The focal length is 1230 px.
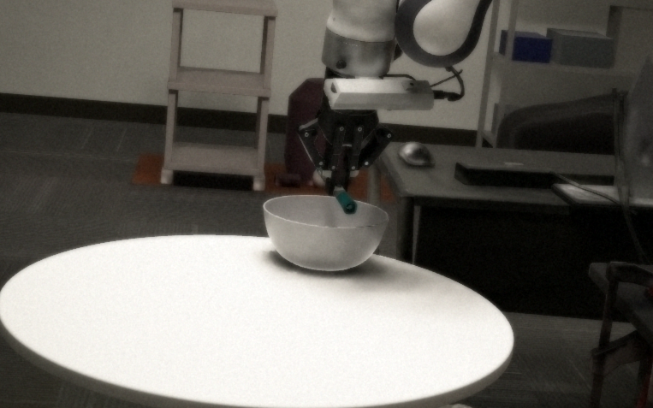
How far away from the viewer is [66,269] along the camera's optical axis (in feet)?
5.03

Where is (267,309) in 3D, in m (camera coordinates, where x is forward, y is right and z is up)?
(1.456, -0.070, -0.125)

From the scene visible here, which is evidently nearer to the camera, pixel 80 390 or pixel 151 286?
pixel 151 286

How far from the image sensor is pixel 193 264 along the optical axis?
1.60 meters

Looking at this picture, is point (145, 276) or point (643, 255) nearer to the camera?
point (145, 276)

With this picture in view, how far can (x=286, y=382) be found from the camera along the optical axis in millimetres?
1239

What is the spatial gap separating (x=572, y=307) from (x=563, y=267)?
92 millimetres

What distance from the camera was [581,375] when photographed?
133.53 inches

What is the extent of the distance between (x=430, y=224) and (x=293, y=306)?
102.8 cm

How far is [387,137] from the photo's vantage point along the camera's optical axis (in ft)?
5.30

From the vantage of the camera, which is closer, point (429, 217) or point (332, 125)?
point (332, 125)

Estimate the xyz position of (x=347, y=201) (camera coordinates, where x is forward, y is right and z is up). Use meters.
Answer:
(1.588, 0.028, 0.003)

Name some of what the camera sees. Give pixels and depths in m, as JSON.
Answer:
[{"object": "gray bowl", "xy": [317, 224], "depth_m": 1.729}, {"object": "long black box", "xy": [466, 175], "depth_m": 2.564}, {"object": "shiny gray dome", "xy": [411, 153], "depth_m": 2.715}]

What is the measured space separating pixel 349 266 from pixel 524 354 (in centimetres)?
199.8

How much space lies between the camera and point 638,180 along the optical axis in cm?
251.9

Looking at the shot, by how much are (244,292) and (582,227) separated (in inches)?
46.38

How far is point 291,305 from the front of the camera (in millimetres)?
1476

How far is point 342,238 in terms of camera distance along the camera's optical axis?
1.58 m
